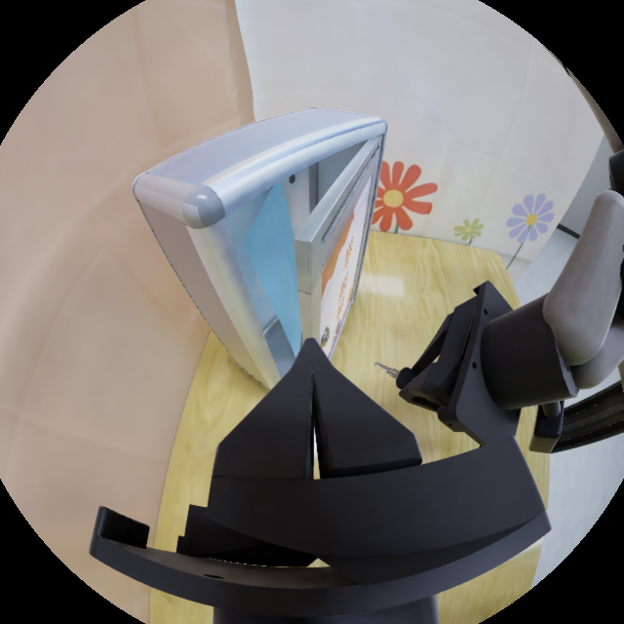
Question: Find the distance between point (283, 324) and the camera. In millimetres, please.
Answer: Approximately 246 millimetres

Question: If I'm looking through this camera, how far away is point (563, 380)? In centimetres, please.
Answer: Approximately 6.2 centimetres

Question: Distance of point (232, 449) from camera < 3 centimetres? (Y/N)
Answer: N

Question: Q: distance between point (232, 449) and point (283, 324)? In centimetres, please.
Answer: Approximately 20.5 centimetres

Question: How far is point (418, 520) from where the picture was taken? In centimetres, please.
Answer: Approximately 3.0 centimetres

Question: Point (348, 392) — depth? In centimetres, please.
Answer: Approximately 6.4 centimetres

